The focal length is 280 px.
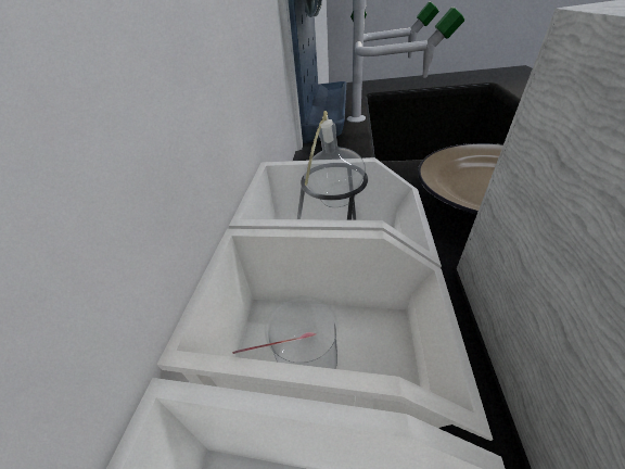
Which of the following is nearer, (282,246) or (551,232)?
(551,232)

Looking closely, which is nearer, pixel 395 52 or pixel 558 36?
pixel 558 36

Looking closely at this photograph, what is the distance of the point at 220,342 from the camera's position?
273mm

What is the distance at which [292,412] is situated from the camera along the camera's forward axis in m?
0.168

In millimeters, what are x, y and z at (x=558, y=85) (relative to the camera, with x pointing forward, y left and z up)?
(203, -162, 100)

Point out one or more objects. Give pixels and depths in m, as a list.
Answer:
- dark grey ring stand (329, 198): 0.313 m

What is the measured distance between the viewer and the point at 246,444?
21.6cm

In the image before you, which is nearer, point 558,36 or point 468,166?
point 558,36

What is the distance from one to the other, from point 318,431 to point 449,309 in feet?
0.535

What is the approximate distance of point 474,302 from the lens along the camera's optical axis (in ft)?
1.068

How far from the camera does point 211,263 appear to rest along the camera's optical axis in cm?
26.6

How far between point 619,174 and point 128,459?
12.15 inches

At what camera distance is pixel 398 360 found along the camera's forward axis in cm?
29.7

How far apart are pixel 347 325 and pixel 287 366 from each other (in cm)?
15.3

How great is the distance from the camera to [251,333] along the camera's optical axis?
1.074ft

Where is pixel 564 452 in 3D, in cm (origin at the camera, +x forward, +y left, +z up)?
(19.5, -15.9, -13.9)

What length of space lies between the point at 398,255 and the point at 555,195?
12.4cm

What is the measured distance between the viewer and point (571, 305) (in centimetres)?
19.1
